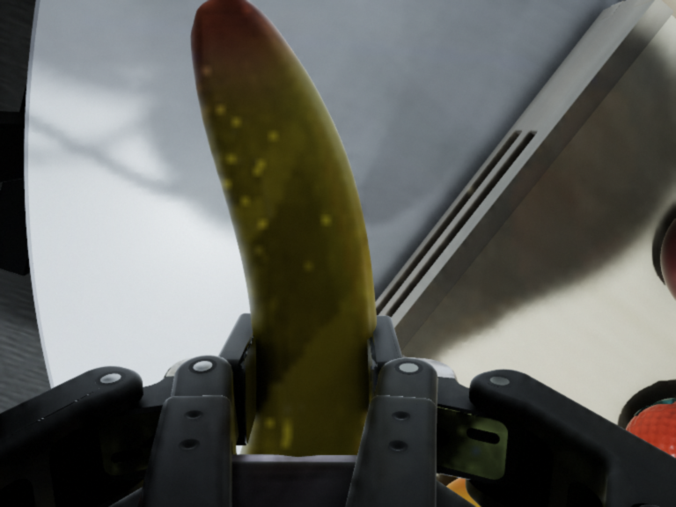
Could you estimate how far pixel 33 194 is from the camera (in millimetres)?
279

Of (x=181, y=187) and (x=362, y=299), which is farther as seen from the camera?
(x=181, y=187)

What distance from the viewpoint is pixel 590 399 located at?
252 mm

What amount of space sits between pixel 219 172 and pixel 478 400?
0.081 meters

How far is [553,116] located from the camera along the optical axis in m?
0.234

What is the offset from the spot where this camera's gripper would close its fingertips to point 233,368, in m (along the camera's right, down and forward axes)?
(-0.017, -0.001, -0.039)

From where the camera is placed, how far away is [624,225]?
235 mm

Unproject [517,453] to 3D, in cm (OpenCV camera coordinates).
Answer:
(3.7, 4.1, 11.9)

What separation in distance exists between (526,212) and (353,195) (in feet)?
0.366

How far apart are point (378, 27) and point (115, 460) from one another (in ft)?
0.715

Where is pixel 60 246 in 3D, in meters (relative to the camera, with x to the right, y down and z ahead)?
(-0.137, -0.003, 0.285)

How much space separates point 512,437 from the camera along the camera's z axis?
0.117m

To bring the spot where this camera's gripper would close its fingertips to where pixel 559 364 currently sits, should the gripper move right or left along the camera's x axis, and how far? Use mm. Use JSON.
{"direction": "right", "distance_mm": 102}

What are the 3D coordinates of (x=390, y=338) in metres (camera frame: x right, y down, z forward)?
(0.014, 0.022, 0.150)

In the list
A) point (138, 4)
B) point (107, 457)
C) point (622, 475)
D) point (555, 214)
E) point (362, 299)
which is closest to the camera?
point (622, 475)

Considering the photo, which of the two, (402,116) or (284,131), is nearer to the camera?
(284,131)

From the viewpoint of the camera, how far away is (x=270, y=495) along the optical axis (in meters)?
0.087

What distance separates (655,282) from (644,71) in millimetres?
85

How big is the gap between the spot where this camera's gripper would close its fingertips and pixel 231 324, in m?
0.132

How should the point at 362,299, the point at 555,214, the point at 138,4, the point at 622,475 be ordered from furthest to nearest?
the point at 138,4 → the point at 555,214 → the point at 362,299 → the point at 622,475

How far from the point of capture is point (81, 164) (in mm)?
277

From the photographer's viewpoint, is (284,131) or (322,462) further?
(284,131)

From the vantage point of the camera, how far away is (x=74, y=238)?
28.4 centimetres

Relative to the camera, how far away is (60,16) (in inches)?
10.33

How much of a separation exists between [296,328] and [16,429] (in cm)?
6.3

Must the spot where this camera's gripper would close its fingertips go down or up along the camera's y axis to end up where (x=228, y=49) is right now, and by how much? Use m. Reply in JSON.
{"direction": "up", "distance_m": 0.075}
